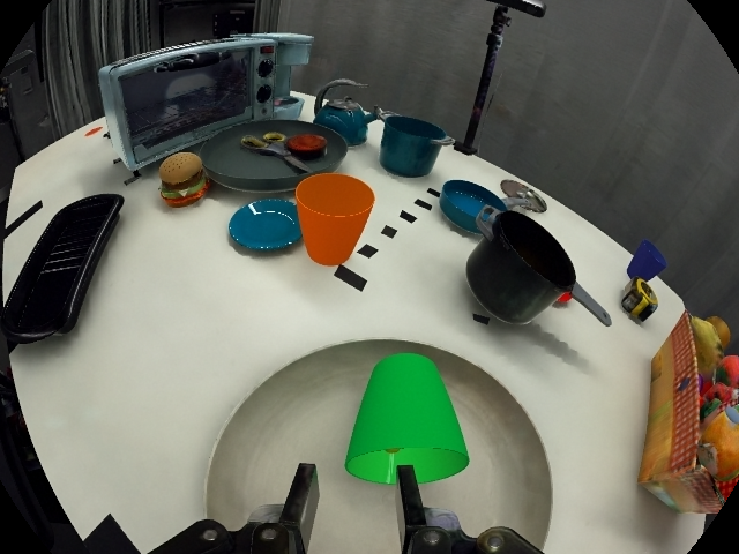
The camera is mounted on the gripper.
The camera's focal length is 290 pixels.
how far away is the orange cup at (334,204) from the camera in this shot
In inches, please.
12.7 inches
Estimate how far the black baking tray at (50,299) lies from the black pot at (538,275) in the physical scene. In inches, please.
21.5 inches
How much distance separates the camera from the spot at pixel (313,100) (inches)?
29.1 inches
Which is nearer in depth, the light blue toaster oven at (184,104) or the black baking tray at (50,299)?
the black baking tray
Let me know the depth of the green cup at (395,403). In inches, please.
6.2 inches
